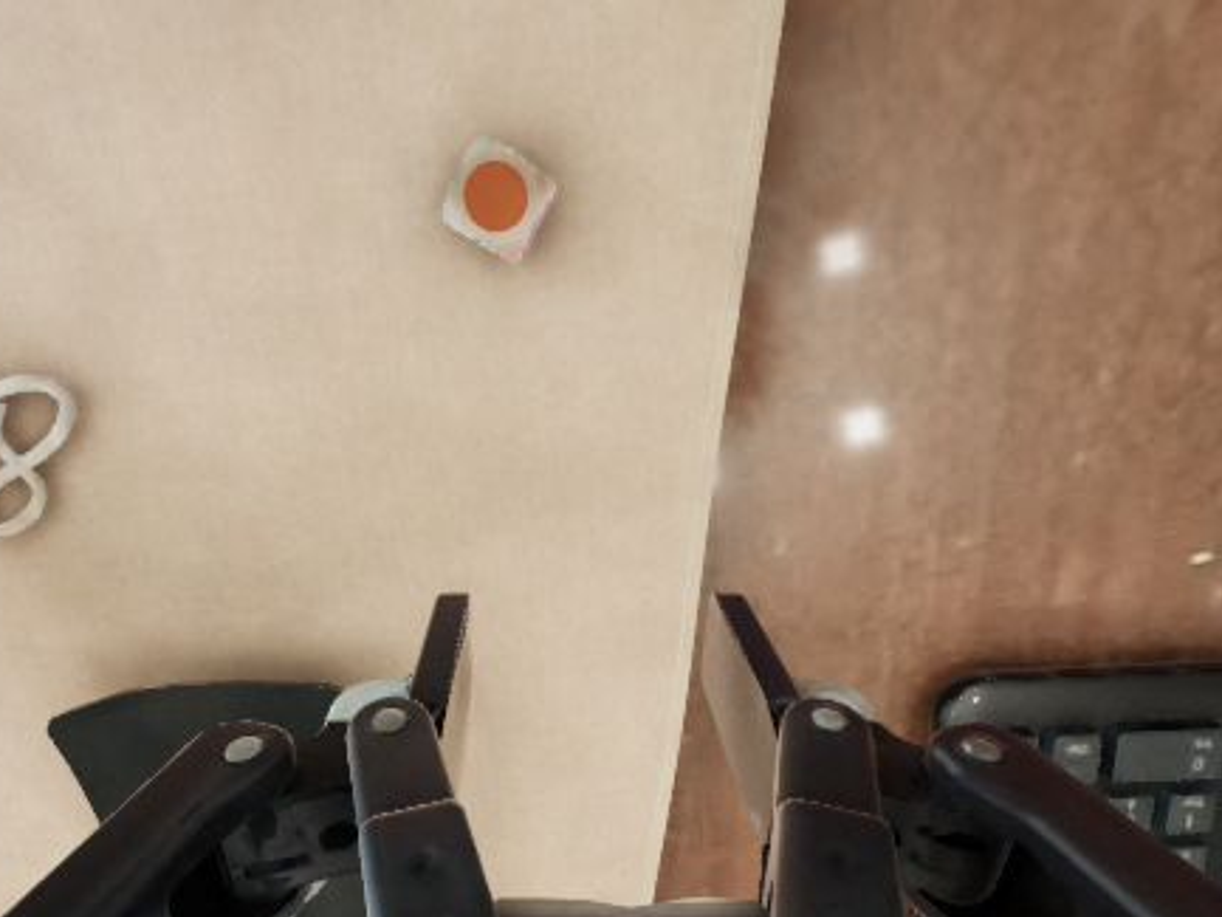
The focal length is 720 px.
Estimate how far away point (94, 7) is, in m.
0.17
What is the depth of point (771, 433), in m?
0.21
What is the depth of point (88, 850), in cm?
7.9
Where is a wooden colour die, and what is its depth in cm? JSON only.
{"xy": [492, 193], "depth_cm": 16.4}
